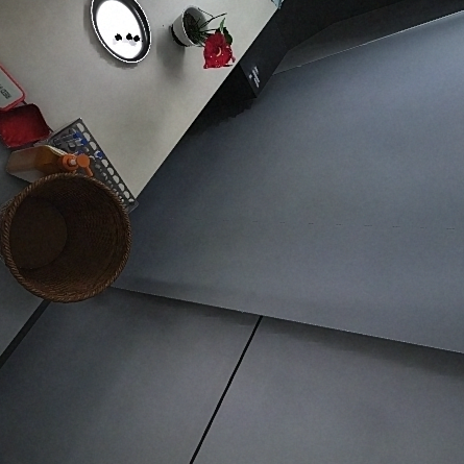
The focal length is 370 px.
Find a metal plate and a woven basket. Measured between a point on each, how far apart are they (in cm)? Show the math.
Metal plate: pixel (113, 1), depth ≈ 108.2 cm
Woven basket: pixel (75, 242), depth ≈ 100.3 cm
Gap in the image plane ≈ 70.7 cm
Depth gap = 108.2 - 100.3 = 7.9 cm
Distance = √(gap in the image plane² + depth gap²) = √(70.7² + 7.9²) = 71.1 cm
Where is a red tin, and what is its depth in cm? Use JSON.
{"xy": [14, 120], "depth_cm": 90.1}
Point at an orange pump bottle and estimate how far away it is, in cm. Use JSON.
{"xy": [45, 156], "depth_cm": 79.0}
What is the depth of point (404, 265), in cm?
88.4
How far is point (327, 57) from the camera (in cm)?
191.9
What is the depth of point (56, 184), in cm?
84.7
